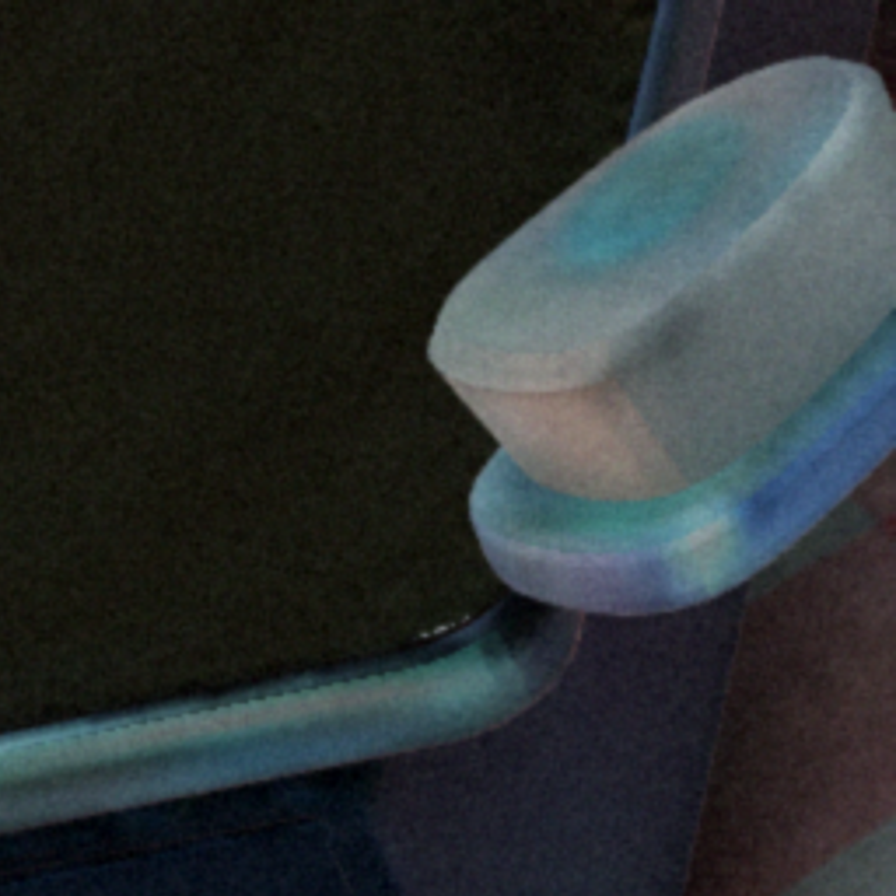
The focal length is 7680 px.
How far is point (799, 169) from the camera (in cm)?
34.7
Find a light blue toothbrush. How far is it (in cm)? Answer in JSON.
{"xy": [652, 456], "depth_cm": 34.6}
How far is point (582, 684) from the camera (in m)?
0.493
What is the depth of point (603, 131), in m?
0.480
